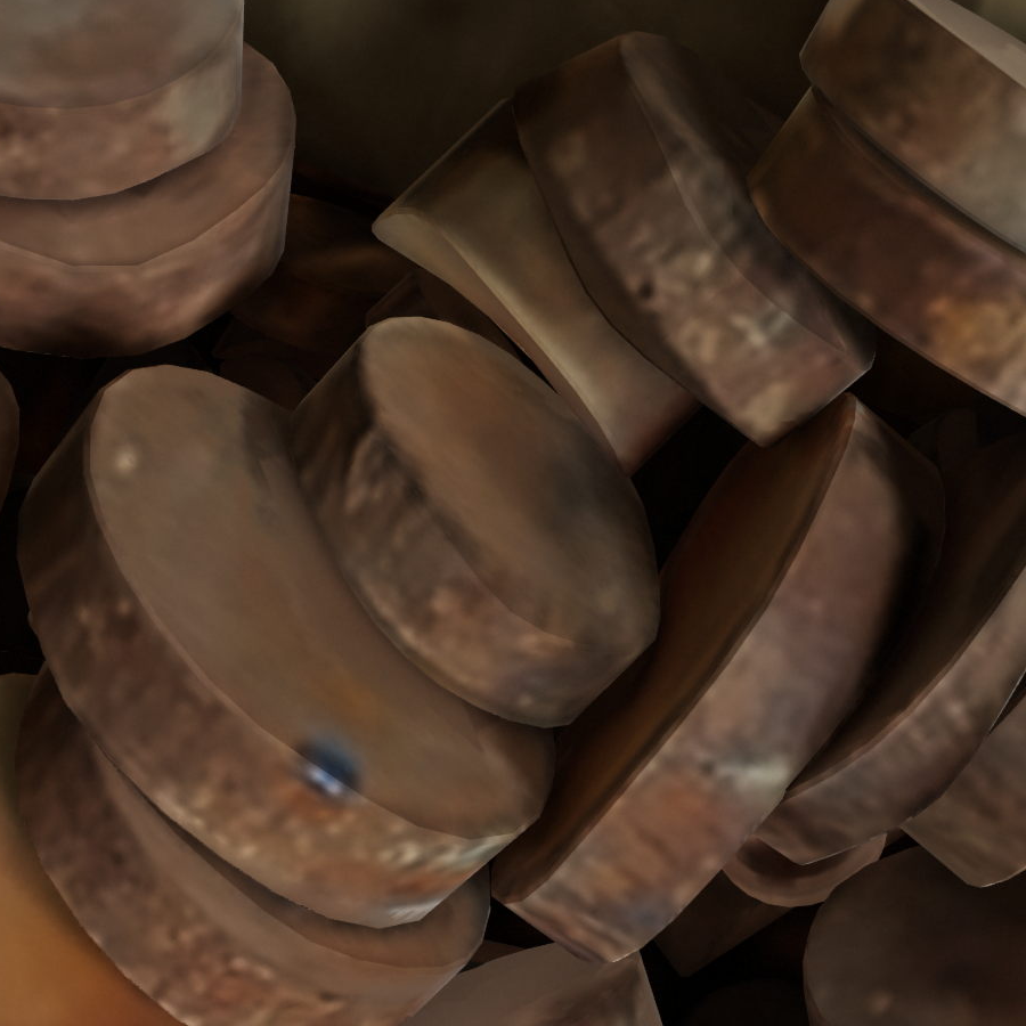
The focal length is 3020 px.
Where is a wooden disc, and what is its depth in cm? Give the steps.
Location: (470, 522)
Opposite edges: (329, 370), (623, 670)
Size in pixels = √((623 − 329)² + (670 − 370)²) = 420 px
Physical size ≈ 6.1 cm
Distance from the camera = focal length × physical size ÷ size in pixels = 3020 × 6.1 ÷ 420 = 43.9 cm
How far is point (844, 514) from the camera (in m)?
0.401
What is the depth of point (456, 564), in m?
0.416
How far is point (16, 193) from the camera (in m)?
0.460
